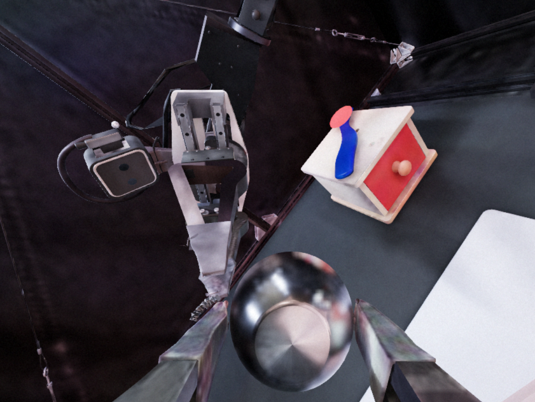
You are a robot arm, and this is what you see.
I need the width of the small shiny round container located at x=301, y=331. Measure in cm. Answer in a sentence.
Width-wise, the small shiny round container located at x=301, y=331 comes in at 5 cm.
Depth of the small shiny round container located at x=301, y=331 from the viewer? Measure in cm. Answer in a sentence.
The small shiny round container located at x=301, y=331 sits 8 cm from the camera.
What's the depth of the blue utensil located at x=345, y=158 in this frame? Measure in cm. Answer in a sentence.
The blue utensil located at x=345, y=158 appears at a camera distance of 35 cm.
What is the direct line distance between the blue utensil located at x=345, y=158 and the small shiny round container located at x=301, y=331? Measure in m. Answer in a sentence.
The blue utensil located at x=345, y=158 and the small shiny round container located at x=301, y=331 sit about 0.30 m from each other.
